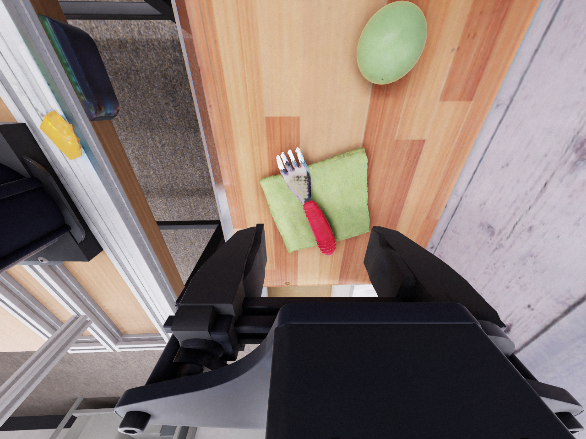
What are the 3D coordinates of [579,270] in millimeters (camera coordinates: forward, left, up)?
(118, -177, -31)

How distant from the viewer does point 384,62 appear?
120 mm

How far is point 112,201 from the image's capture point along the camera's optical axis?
0.192 meters

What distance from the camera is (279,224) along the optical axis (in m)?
0.213

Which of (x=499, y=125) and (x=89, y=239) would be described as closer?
(x=499, y=125)

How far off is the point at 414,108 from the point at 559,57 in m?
0.080

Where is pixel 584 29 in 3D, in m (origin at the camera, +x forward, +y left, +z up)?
(0.114, -0.174, 0.114)

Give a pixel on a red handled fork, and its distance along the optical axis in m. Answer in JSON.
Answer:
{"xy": [325, 234], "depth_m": 0.210}

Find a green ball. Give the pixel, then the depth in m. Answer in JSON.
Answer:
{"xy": [402, 38], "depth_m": 0.111}

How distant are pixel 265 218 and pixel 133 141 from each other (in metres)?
0.728

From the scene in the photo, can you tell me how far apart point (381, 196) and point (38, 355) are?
462 millimetres

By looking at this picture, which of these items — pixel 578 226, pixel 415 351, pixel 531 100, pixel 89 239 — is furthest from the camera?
pixel 89 239

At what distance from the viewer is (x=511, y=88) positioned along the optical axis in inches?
5.95

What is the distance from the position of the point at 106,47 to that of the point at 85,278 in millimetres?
658

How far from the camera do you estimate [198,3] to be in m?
0.129

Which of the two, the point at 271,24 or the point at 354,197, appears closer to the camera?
the point at 271,24

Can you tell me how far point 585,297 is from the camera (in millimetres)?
116

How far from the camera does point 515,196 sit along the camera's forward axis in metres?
0.150

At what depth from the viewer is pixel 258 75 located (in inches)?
5.90
